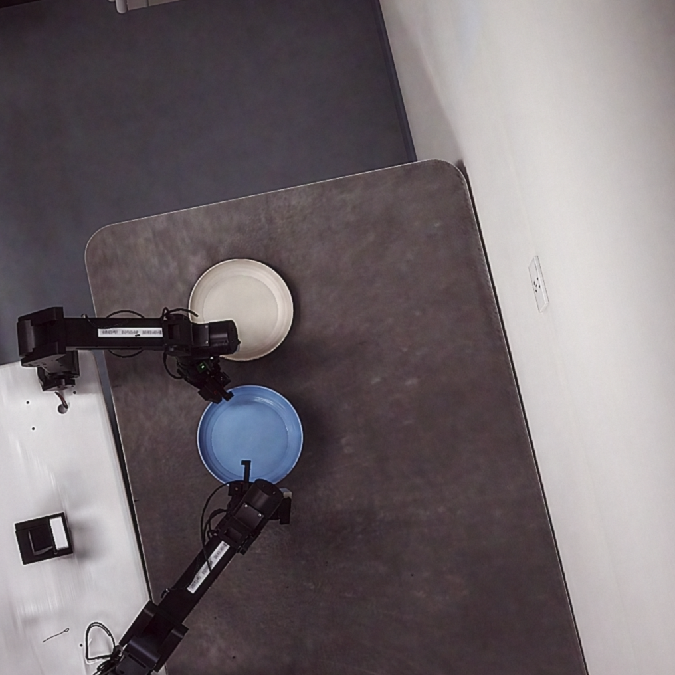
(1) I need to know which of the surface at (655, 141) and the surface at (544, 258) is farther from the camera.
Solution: the surface at (544, 258)
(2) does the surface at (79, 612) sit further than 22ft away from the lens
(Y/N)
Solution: N
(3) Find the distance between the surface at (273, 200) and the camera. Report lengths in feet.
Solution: 15.3ft
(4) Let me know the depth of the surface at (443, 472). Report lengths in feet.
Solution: 15.0ft
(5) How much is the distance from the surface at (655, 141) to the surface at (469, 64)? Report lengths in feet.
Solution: 4.4ft
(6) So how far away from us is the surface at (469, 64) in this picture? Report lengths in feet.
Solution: 14.4ft
